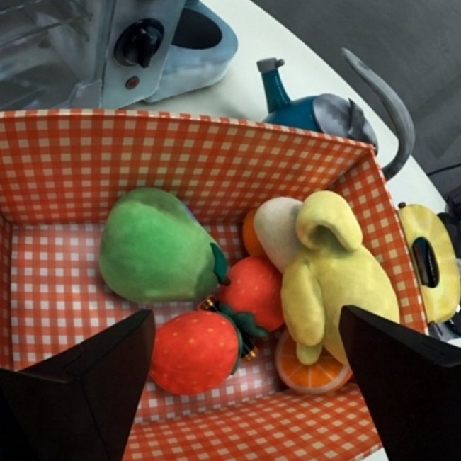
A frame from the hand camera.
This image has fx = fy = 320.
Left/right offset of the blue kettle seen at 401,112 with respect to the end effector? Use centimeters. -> 11.9 cm right.
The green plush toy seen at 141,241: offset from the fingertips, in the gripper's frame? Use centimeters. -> 5.0 cm left, 1.5 cm up, 5.4 cm forward.
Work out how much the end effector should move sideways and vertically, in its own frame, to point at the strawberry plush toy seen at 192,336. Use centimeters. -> 2.5 cm left, 3.3 cm down.
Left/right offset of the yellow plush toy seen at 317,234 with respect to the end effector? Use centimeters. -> 4.0 cm right.
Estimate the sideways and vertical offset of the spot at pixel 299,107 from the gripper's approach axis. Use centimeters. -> 5.2 cm right, 9.7 cm up.
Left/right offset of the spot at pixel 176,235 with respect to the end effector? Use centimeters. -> 3.4 cm left.
